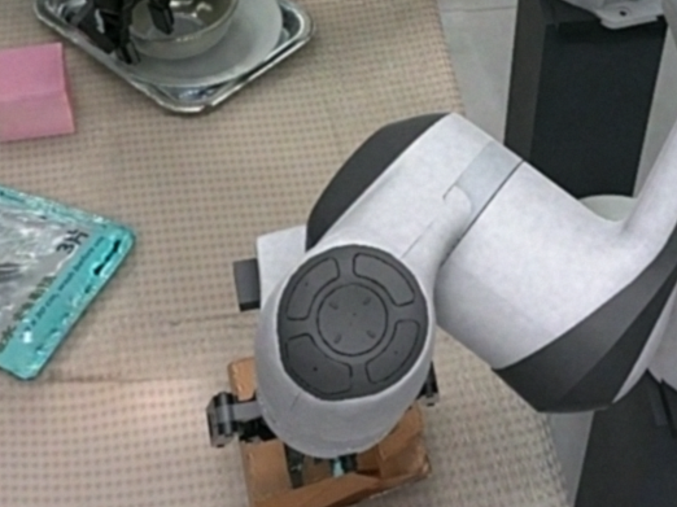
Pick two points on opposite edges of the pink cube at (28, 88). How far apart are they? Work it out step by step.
True size ≈ 8.8 cm
Edge pixels: (23, 48), (34, 137)
Size in pixels = √((34 − 23)² + (137 − 48)²) = 90 px
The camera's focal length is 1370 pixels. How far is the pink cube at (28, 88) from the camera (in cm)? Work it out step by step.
Distance = focal length × true size / size in pixels = 1370 × 8.8 / 90 = 134.0 cm
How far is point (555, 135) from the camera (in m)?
1.620
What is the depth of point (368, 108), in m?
1.383
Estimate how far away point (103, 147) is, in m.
1.327
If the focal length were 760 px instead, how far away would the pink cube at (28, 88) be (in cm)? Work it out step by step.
Distance = focal length × true size / size in pixels = 760 × 8.8 / 90 = 74.3 cm
